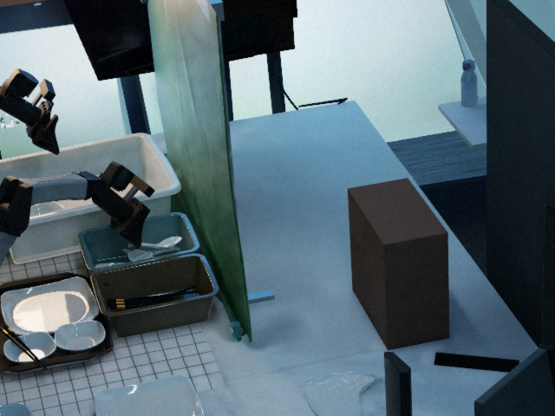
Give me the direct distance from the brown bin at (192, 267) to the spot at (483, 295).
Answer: The spot at (483, 295) lies at a distance from the brown bin at (192, 267) of about 0.76 metres.
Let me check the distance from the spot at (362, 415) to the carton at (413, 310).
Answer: The spot at (362, 415) and the carton at (413, 310) are 0.33 metres apart.
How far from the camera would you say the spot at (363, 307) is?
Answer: The spot at (363, 307) lies at roughly 4.06 metres from the camera.
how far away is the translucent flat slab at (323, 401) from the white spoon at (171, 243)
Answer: The translucent flat slab at (323, 401) lies at a distance from the white spoon at (171, 243) of about 0.81 metres.
